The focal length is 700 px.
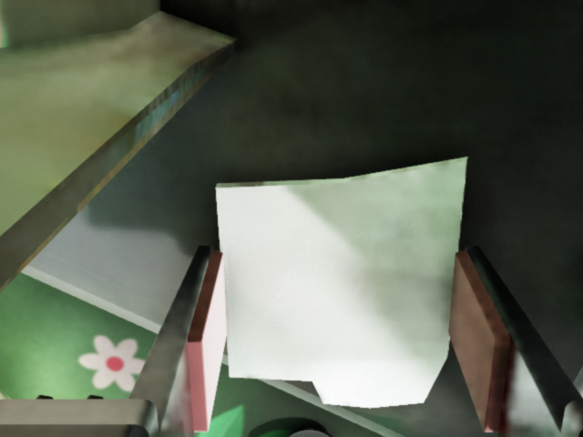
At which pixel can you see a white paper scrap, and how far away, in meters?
(300, 314), 0.181 meters

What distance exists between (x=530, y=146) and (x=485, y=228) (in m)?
0.026

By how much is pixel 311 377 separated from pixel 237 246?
1.68 inches

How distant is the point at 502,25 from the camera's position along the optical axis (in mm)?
173

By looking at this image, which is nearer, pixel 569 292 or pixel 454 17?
pixel 454 17

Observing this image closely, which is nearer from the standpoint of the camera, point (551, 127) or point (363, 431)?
point (551, 127)

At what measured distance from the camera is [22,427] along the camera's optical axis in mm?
104

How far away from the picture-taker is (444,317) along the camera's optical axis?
0.181 metres

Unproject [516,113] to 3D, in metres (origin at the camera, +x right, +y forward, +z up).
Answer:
(0.058, 0.181, 0.027)

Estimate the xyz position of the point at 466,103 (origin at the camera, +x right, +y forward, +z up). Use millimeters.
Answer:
(45, 180, 30)

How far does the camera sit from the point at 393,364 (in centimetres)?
18.7

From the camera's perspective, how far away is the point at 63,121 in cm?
7.4

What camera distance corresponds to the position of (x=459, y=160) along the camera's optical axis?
0.166m

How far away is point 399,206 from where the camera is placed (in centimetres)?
17.0

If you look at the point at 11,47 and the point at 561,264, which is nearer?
the point at 11,47

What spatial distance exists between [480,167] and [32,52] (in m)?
0.126

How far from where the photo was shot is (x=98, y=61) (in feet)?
0.339

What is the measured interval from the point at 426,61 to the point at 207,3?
0.056 m
